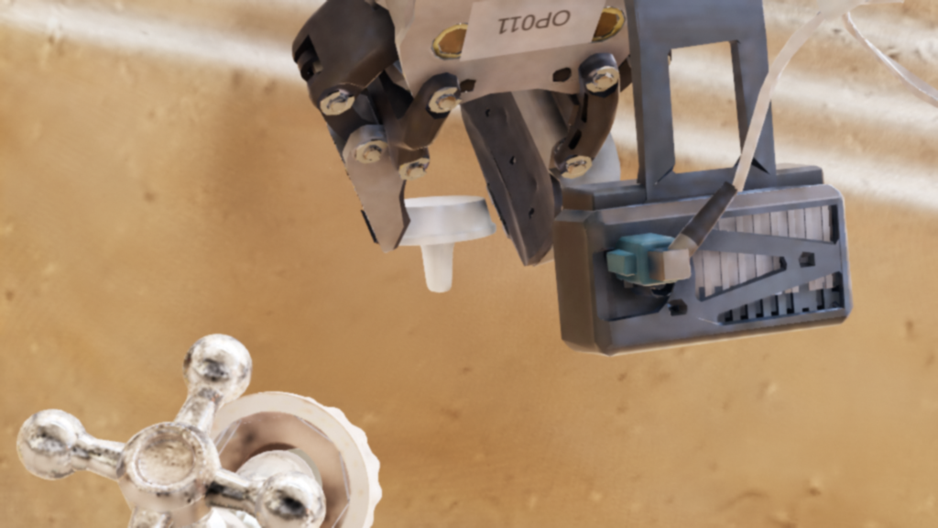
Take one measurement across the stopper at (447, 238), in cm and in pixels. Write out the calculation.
Real span: about 2.6 cm
Edges: (447, 196), (447, 291)
Apparent span = 291 - 196 = 95 px
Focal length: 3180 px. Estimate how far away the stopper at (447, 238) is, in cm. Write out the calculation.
Distance = focal length * real span / apparent span = 3180 * 2.6 / 95 = 87.0 cm
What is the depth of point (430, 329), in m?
1.02
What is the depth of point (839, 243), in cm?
74.1
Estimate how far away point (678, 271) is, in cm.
70.2
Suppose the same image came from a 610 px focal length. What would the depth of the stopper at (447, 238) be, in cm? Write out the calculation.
Distance = focal length * real span / apparent span = 610 * 2.6 / 95 = 16.7 cm
